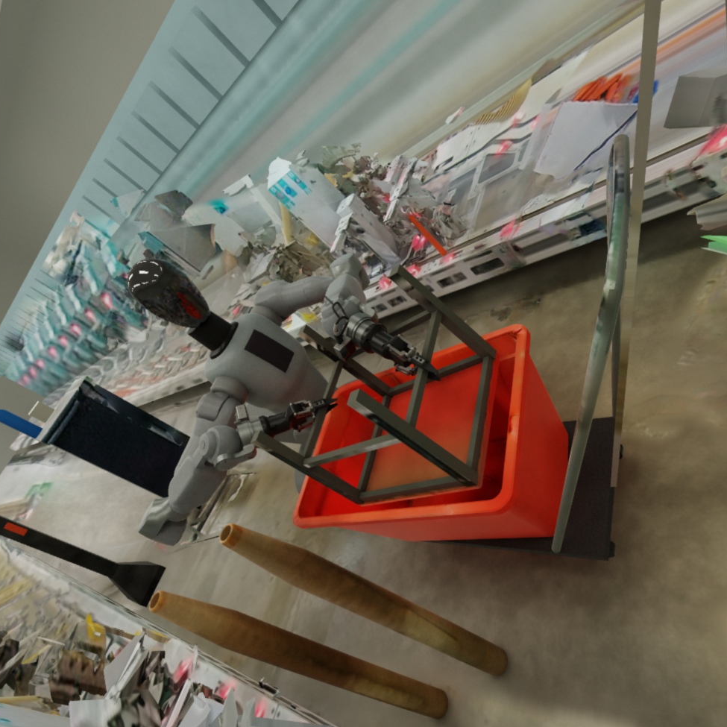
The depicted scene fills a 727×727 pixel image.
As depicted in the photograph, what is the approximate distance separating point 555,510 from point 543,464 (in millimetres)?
116

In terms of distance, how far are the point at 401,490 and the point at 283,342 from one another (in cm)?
66.9

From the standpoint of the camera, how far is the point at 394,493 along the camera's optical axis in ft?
3.846

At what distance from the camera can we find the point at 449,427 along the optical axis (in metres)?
1.180

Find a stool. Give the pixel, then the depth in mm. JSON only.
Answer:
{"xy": [433, 429], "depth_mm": 1220}

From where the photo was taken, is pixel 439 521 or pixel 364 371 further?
pixel 364 371

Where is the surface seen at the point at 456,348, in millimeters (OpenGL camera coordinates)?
(240, 38, -1308)

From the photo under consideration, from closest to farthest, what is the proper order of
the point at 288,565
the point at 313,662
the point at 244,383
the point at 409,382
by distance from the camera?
the point at 288,565
the point at 313,662
the point at 409,382
the point at 244,383

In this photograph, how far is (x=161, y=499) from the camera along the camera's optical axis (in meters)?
1.357

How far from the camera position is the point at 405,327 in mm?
1196

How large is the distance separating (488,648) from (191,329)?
3.901 ft

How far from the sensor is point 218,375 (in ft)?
5.034

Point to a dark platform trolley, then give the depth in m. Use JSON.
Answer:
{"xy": [577, 514], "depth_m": 1.218}

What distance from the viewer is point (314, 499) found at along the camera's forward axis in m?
1.439

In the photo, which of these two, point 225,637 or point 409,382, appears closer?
point 225,637

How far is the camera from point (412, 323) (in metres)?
1.177

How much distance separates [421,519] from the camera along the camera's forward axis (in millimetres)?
1080

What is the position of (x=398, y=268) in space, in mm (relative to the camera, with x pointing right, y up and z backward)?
(73, 200, -1063)

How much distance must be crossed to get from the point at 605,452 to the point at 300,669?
868mm
